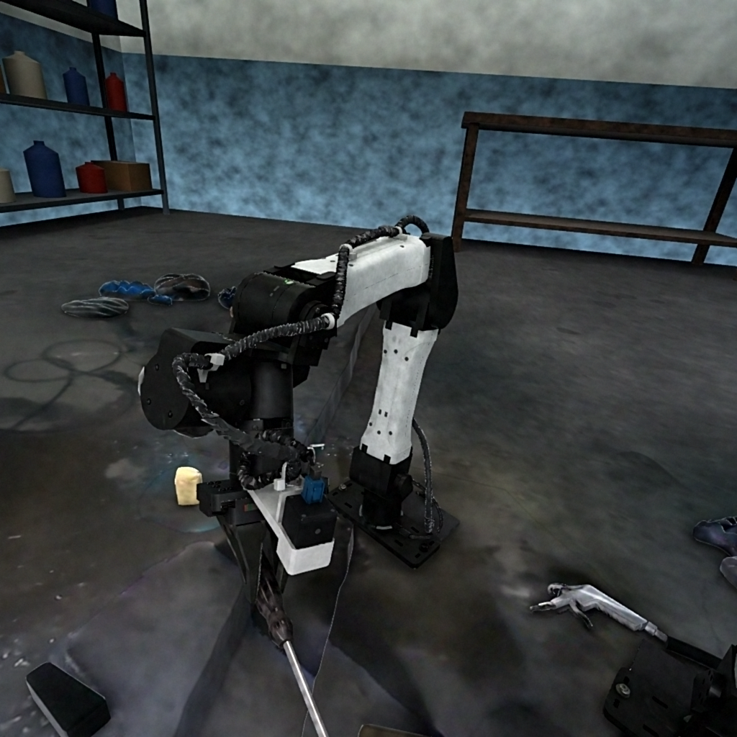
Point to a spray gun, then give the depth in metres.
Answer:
(572, 595), 0.632 metres

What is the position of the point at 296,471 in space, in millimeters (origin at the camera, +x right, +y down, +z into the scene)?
(-51, 73, 320)

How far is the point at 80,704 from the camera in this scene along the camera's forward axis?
44.8 cm

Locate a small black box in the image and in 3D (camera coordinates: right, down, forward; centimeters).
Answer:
(59,707), at (-30.3, 33.2, 44.5)

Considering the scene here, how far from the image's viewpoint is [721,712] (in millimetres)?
393

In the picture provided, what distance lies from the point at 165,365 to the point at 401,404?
1.147ft

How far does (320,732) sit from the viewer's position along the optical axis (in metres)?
0.307

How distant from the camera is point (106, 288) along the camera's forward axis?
5.358 ft

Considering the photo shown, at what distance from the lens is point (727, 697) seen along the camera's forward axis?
391 millimetres

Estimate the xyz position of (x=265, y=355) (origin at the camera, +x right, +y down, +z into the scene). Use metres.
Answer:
(-0.082, -0.010, 0.365)

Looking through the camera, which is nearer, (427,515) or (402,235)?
(402,235)

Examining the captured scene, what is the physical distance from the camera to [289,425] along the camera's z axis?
1.303ft

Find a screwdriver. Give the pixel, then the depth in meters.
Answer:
[280,635], 0.357 meters

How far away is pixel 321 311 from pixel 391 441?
1.003 ft

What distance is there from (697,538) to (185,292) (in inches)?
64.21

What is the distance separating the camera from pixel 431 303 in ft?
1.834

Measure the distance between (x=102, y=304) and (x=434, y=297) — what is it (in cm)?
140.3

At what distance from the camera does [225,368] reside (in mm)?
344

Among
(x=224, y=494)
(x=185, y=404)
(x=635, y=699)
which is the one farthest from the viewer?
(x=635, y=699)

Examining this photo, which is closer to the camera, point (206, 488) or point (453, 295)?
point (206, 488)
